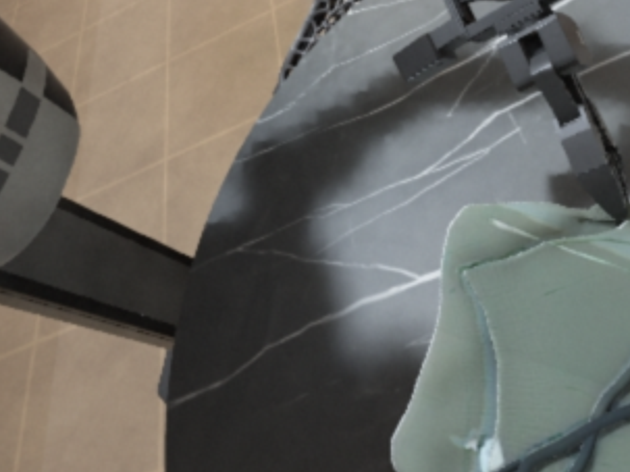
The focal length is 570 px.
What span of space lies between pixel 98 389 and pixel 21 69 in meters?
1.51

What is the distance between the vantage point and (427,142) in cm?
74.9

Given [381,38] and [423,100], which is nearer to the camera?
[423,100]

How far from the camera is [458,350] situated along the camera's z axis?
0.48m

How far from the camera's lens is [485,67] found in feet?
2.44

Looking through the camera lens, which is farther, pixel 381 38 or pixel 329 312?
pixel 381 38

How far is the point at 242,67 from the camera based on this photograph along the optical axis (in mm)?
2188

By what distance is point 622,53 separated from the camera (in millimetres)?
647

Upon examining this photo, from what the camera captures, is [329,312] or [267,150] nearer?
[329,312]

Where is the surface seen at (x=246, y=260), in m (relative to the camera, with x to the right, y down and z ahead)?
(-0.088, 0.028, 0.830)

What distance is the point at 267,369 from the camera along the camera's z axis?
2.470 ft

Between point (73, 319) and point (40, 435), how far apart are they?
117.9 cm

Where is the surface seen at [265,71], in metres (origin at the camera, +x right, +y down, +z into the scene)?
(-0.181, -0.620, 2.117)

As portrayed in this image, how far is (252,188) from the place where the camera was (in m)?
0.87

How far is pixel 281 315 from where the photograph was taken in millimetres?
770

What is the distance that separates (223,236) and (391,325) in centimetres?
30.3

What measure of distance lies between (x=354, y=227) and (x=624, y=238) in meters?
0.38
